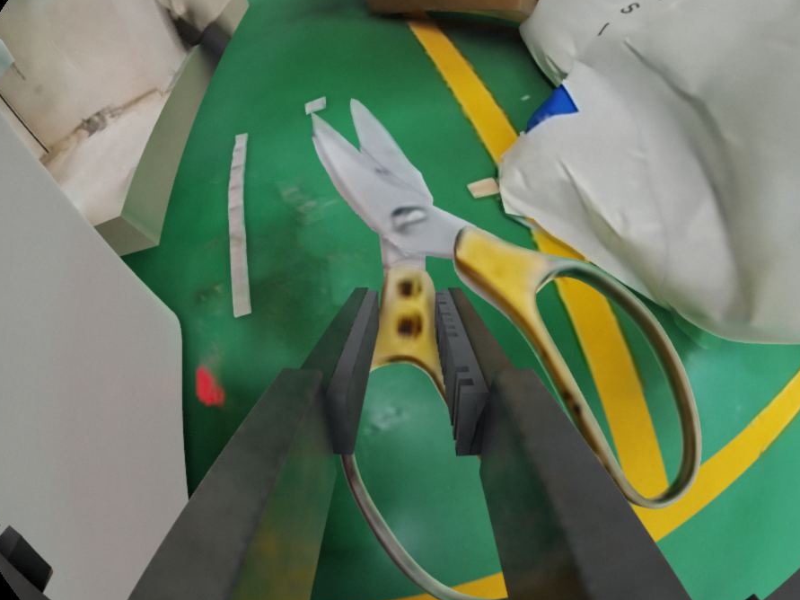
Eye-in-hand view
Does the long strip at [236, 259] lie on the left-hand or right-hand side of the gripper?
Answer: Left
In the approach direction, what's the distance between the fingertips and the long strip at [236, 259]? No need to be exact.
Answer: 0.25 metres
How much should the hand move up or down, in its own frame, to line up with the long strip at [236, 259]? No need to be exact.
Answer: Down 0.03 metres
